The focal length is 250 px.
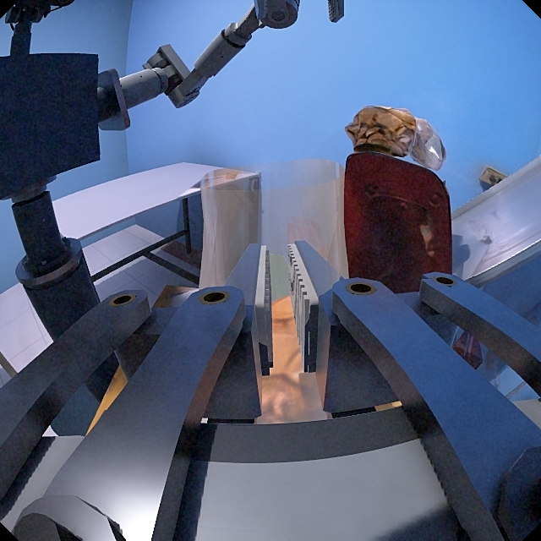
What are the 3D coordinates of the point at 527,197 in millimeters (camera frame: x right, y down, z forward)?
(738, -210, 442)

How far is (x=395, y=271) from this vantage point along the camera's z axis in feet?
1.476

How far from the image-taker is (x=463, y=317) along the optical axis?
0.114 feet

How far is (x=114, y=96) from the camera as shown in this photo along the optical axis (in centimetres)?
35.6

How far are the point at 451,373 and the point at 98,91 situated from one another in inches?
24.32

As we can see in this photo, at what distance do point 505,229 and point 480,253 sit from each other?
10.8cm

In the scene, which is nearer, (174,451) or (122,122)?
(174,451)

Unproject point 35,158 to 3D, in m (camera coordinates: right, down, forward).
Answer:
(-0.364, -0.174, 0.247)

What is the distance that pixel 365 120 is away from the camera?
0.373 metres

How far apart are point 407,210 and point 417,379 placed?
0.444m

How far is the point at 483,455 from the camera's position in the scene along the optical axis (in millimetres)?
12

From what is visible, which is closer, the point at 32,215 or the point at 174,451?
the point at 174,451

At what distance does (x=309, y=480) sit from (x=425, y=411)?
0.51 inches

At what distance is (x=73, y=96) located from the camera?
0.265 metres

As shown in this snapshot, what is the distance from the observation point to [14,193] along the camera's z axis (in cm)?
24.8

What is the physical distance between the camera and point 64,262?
0.364 m

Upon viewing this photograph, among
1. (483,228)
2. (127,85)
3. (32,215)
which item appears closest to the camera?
(32,215)

